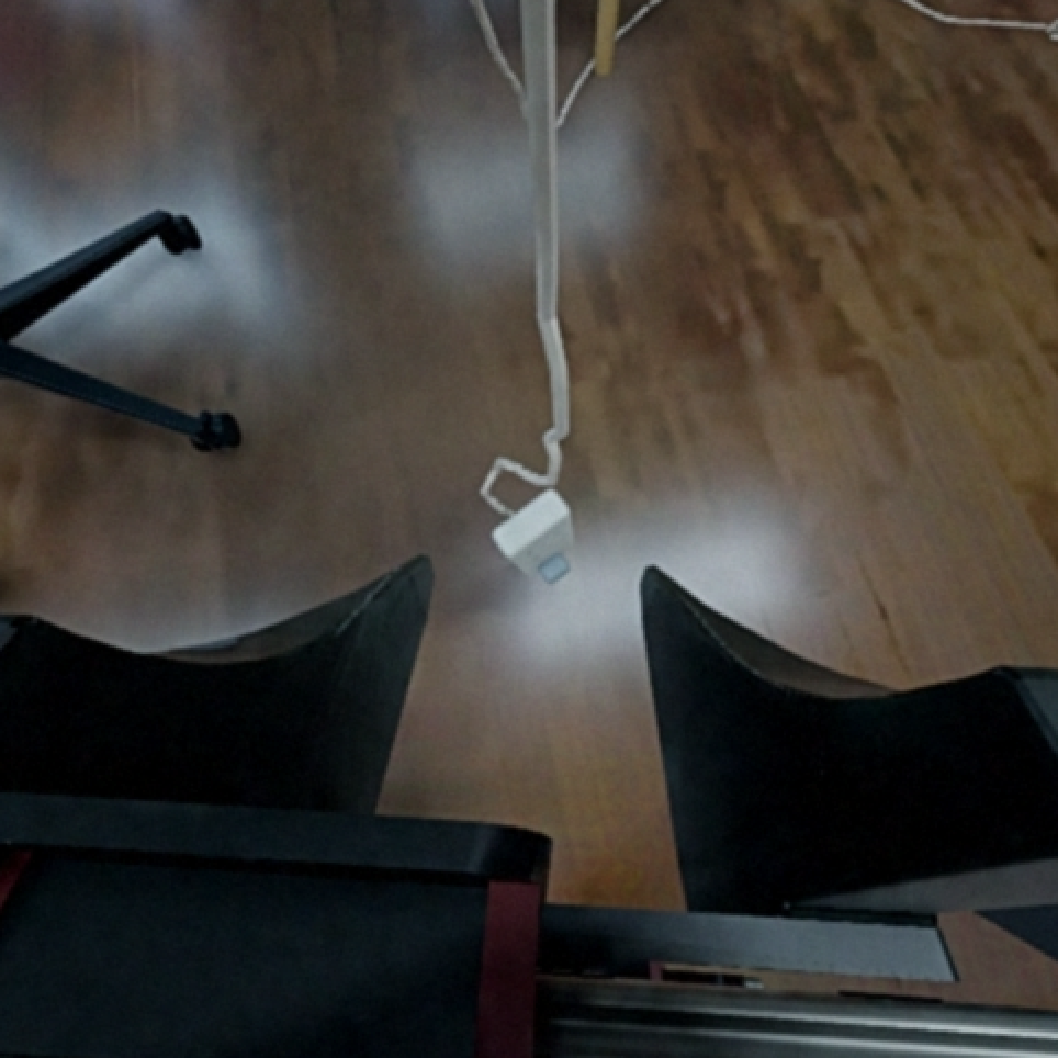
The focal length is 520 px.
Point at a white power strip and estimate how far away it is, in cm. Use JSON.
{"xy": [519, 541], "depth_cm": 46.0}
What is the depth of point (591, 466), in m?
0.80
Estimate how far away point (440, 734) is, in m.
0.69
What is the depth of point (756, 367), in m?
0.85
